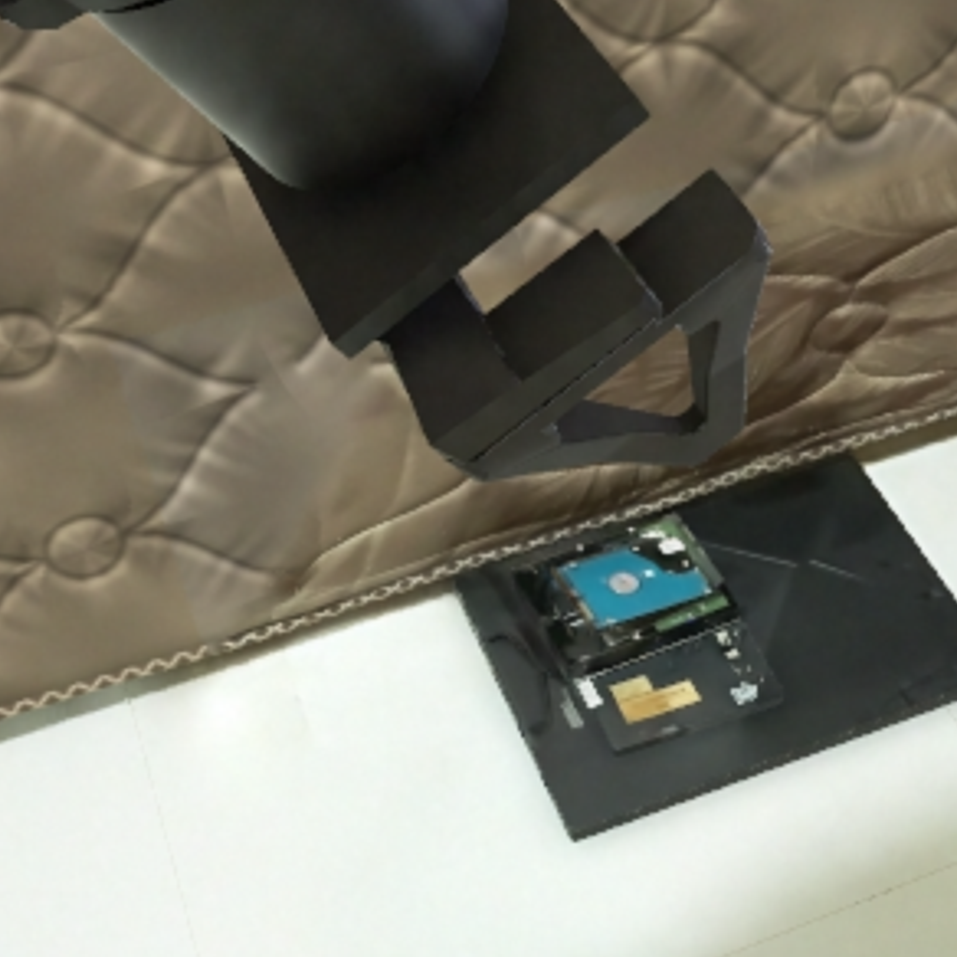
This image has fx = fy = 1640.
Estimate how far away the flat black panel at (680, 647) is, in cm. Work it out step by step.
Physical size ≈ 37.0 cm
Edges: (508, 711), (925, 557)
Size in the image = √((925 − 508)² + (711 − 557)²) = 445 px
Depth = focal length × physical size / size in the image = 1640 × 37.0 / 445 = 136.4 cm
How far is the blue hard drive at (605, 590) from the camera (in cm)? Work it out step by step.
Physical size ≈ 12.0 cm
Edges: (553, 607), (694, 563)
Size in the image = √((694 − 553)² + (607 − 563)²) = 148 px
Depth = focal length × physical size / size in the image = 1640 × 12.0 / 148 = 133.0 cm
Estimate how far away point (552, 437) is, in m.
0.292
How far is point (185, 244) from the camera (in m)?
1.086
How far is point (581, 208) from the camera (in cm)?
118.7
